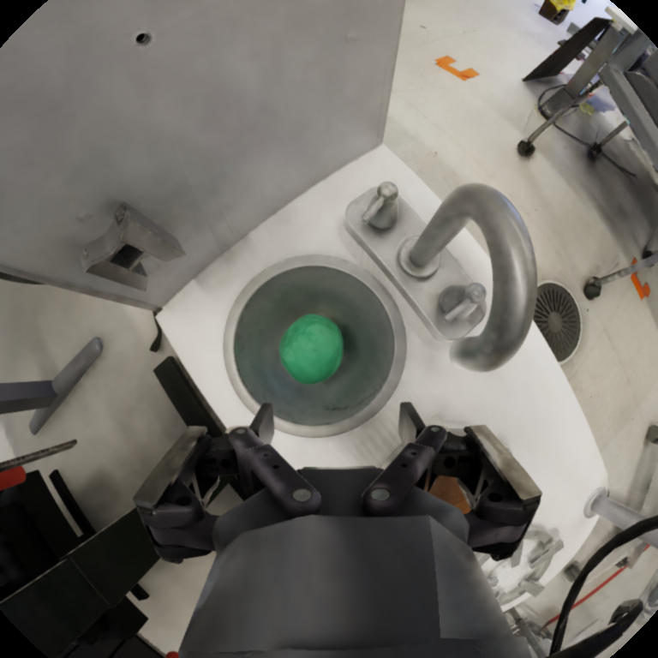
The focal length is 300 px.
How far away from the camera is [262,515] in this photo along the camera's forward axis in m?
0.081

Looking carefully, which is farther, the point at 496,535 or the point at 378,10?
the point at 378,10

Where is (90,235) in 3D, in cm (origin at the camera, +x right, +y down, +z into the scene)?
(-14.5, -5.7, 13.4)

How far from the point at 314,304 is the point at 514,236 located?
237mm

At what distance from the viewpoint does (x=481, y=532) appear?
7.4 cm

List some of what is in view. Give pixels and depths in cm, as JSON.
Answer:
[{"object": "tap knob", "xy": [463, 301], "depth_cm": 19.5}, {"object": "tap spout", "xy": [511, 317], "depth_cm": 10.2}, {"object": "green ball", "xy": [316, 345], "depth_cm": 25.9}, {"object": "chair", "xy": [596, 152], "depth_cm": 68.3}, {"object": "panel", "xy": [27, 278], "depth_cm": 11.4}]

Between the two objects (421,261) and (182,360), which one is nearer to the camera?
(421,261)

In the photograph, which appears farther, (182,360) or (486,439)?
(182,360)

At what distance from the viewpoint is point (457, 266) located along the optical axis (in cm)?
24.4

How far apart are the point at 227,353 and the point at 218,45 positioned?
0.237 meters

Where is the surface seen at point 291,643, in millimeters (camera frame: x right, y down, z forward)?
(-5, 45, 25)

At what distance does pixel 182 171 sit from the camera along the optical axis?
0.152m

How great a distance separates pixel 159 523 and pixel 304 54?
233 mm

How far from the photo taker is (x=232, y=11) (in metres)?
0.074

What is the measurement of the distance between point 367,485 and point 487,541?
5.0cm

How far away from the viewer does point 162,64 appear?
0.080 meters

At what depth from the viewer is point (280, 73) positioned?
0.127 m

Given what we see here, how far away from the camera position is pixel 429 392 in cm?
25.3
